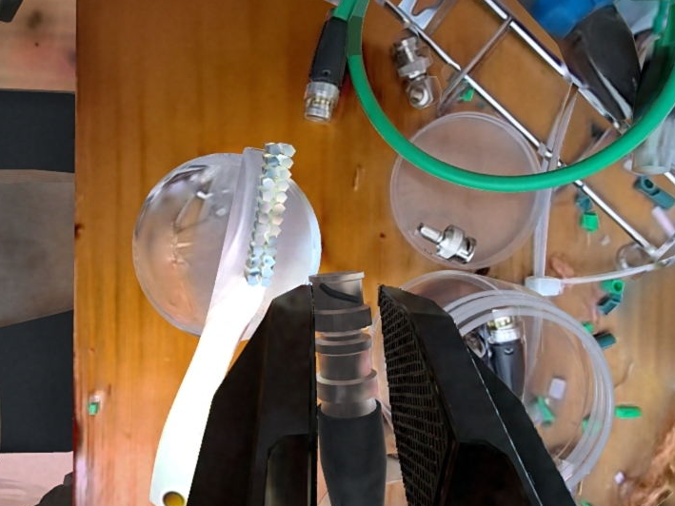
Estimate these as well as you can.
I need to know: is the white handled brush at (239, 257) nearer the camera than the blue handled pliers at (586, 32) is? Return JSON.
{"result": true}

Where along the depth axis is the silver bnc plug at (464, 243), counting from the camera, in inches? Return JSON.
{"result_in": 6.9}

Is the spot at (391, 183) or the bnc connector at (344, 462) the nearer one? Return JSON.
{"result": "bnc connector at (344, 462)"}

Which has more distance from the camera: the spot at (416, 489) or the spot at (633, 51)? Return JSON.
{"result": "spot at (633, 51)"}

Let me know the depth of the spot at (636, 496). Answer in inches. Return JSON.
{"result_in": 8.1}

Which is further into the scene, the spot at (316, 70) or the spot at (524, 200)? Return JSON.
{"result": "spot at (524, 200)"}

